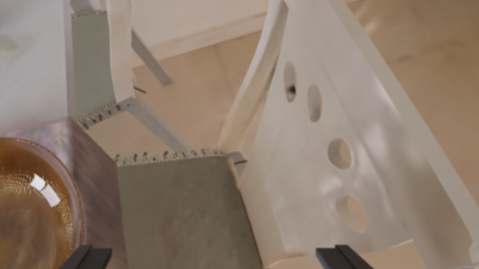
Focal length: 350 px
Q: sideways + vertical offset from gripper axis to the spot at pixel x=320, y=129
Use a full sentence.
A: Before approaching the spot at pixel x=320, y=129, the arm must first move 0.134 m right and 0.019 m up.
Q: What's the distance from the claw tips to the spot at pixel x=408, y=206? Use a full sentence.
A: The straight-line distance between the gripper tips and the spot at pixel x=408, y=206 is 0.204 m.
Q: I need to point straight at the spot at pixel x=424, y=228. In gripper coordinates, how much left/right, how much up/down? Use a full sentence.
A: To center the spot at pixel x=424, y=228 on the tool axis, the gripper moves 0.160 m right and 0.035 m down.
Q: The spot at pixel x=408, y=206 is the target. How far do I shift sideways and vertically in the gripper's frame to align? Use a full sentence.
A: The alignment correction needed for the spot at pixel x=408, y=206 in the end effector's frame is 0.157 m right and 0.024 m down.
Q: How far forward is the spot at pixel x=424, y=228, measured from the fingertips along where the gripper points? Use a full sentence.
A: Along where the gripper points, the separation between its tips and the spot at pixel x=424, y=228 is 0.113 m.
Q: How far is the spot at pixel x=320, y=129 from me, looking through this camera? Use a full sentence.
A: In camera coordinates, the spot at pixel x=320, y=129 has a depth of 0.406 m.
